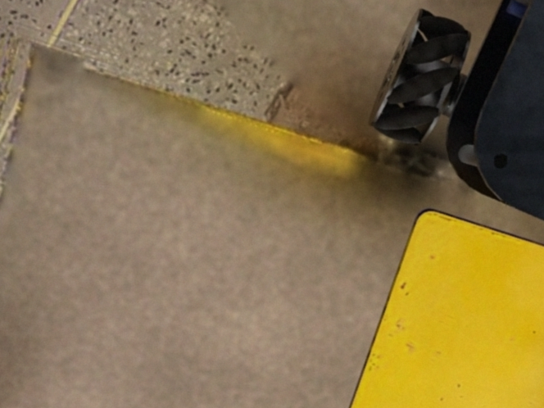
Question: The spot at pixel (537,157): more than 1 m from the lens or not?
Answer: no

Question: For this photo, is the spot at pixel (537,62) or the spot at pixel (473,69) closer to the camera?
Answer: the spot at pixel (537,62)

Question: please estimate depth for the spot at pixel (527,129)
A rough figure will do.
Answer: roughly 0.62 m

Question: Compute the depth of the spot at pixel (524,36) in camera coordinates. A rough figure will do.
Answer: roughly 0.61 m

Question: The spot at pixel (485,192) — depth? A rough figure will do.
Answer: roughly 0.76 m

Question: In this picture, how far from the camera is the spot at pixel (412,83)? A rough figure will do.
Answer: roughly 0.74 m

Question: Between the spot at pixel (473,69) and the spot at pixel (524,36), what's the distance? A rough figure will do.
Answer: roughly 0.14 m

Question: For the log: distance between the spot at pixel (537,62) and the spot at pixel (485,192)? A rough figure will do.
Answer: roughly 0.18 m

